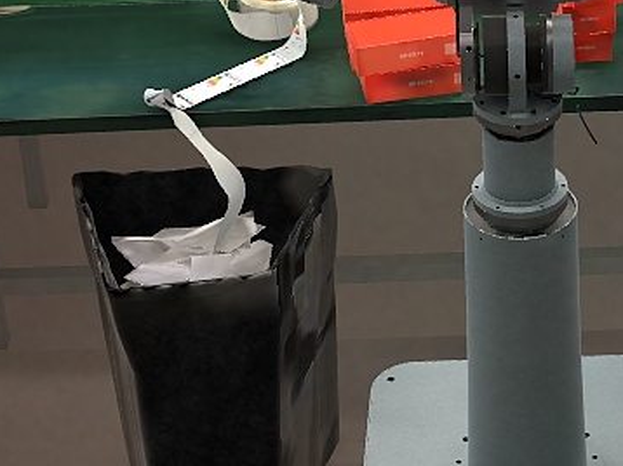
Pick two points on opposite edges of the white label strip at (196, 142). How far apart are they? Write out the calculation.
Actual span: about 24.3 cm
Opposite edges: (163, 90), (239, 211)
Apparent span = sqrt((239 - 163)^2 + (211 - 90)^2) = 143 px
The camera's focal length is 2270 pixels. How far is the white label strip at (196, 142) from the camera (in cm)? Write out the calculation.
Depth = focal length * actual span / apparent span = 2270 * 24.3 / 143 = 385.7 cm
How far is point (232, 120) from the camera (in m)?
3.74
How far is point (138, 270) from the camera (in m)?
3.68
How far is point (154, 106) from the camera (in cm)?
375.0
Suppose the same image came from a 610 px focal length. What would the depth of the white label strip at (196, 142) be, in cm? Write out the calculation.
Depth = focal length * actual span / apparent span = 610 * 24.3 / 143 = 103.7 cm
